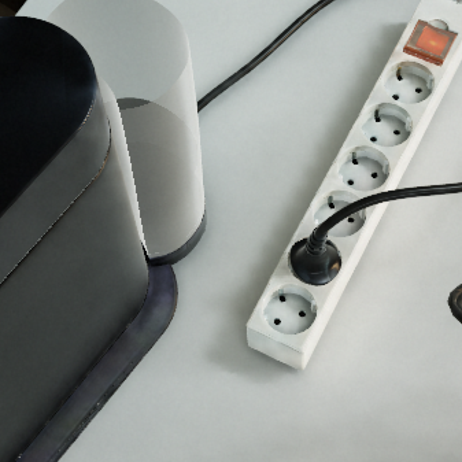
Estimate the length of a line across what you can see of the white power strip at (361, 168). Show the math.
Actual span ≈ 5.3 cm
Edges: (337, 156), (396, 186)
Span in the image = √((396 - 337)² + (186 - 156)²) = 66 px
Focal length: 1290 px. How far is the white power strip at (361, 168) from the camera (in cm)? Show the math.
Distance = focal length · actual span / span in the image = 1290 · 5.3 / 66 = 103.6 cm
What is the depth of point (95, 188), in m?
0.776
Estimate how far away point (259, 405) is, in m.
0.935
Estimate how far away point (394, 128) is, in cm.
100.3
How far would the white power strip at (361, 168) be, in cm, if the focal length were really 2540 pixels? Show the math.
Distance = focal length · actual span / span in the image = 2540 · 5.3 / 66 = 204.0 cm
